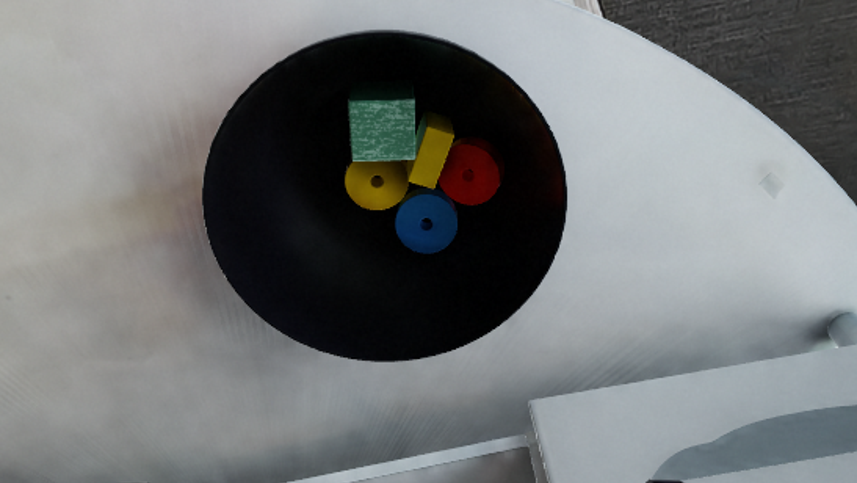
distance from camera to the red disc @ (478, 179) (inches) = 14
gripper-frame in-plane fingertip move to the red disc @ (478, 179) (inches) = right by 1; down by 2
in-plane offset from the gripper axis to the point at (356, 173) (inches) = left by 1; down by 2
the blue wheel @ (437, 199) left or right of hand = right
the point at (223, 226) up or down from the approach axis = down
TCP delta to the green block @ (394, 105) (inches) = left by 0; up by 0; forward by 8
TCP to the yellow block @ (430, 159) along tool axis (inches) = 8
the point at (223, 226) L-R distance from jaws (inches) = left by 4
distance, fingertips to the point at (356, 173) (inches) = 9
